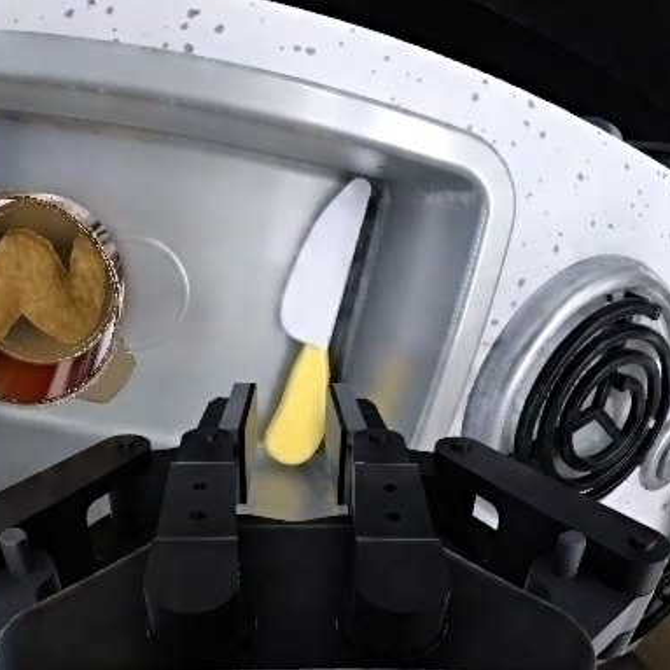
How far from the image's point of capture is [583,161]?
17.4cm

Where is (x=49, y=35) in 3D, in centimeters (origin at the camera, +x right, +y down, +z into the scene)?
(-7.8, -8.4, 10.8)

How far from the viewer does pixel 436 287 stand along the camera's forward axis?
0.615ft

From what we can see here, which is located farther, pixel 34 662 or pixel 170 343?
pixel 170 343

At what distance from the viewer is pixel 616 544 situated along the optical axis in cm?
7.3

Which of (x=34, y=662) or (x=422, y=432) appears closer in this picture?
(x=34, y=662)

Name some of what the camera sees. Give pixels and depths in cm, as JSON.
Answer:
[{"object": "white yellow utensil", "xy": [326, 266], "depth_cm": 22.0}, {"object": "brown chicken drumstick", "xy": [18, 266], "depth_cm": 16.6}]

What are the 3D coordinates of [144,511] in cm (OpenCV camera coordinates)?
(-4.2, 4.0, 10.4)

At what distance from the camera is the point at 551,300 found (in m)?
0.180

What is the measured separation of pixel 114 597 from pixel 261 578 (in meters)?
0.022

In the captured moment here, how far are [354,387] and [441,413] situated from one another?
60mm

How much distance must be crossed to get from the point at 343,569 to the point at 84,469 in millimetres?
56

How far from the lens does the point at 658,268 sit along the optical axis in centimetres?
20.6

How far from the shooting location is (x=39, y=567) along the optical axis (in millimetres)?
71

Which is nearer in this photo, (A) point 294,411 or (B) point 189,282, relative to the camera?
(B) point 189,282

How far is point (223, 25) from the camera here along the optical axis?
12.4 cm

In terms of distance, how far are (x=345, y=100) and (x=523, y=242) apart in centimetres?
8.5

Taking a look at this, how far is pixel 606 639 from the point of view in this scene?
0.217 feet
